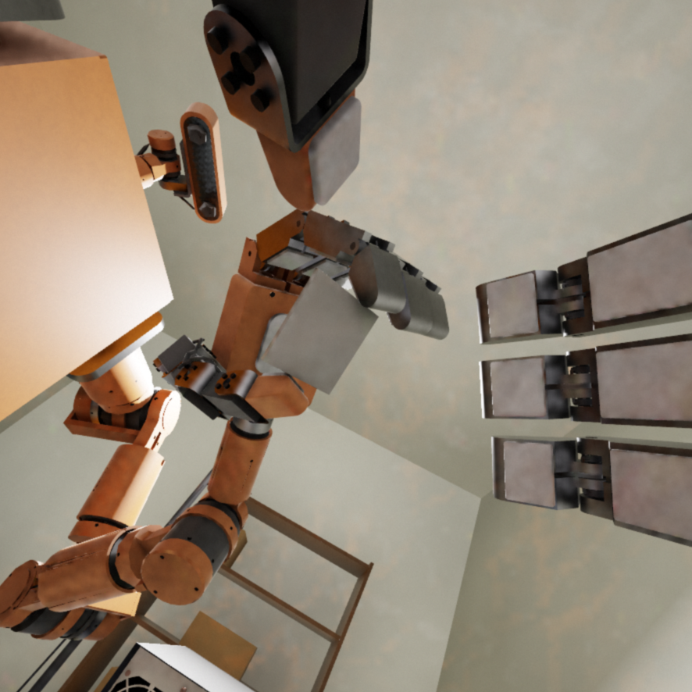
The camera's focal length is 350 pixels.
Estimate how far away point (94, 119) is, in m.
0.349
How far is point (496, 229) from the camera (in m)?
1.443
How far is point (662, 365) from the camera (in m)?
0.121
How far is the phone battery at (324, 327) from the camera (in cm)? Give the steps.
Real size ≈ 6.3 cm
Edges: (294, 377), (347, 292)
Size in pixels = √((347 − 294)² + (377 − 292)²) = 100 px
Distance = focal length × real size / size in pixels = 350 × 6.3 / 100 = 22.1 cm
